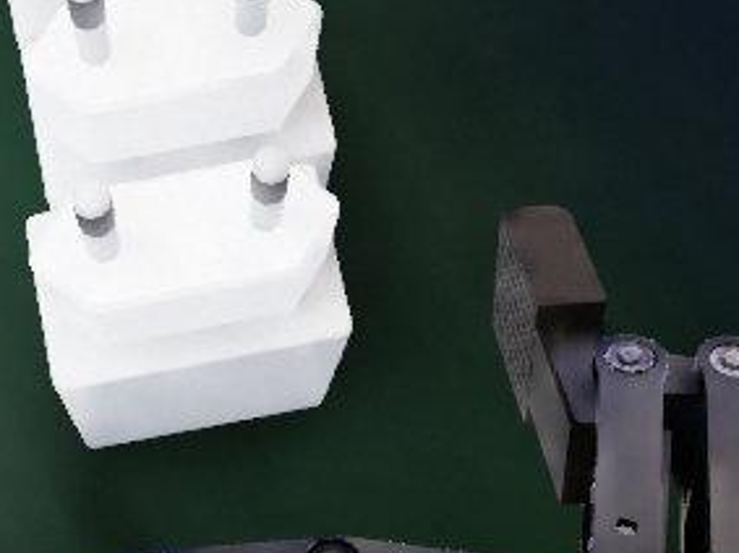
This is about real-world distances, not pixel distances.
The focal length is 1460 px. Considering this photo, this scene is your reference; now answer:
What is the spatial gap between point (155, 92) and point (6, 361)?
74mm

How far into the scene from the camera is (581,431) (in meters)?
0.154

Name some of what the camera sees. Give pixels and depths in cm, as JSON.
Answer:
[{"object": "white plug", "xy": [121, 264], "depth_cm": 15.9}]

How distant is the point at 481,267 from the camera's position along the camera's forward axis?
0.766 ft

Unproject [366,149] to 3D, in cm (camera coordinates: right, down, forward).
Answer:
(-0.1, -2.0, 23.7)

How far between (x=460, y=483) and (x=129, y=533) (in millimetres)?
50

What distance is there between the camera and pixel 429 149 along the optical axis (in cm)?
23.8

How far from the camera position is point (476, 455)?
226 mm

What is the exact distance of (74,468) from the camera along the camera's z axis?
21.8 cm

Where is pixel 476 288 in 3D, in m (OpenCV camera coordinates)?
(0.016, 0.002, 0.232)

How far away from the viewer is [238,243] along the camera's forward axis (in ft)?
0.528

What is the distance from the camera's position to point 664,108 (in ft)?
0.799

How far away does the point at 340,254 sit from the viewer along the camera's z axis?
232mm
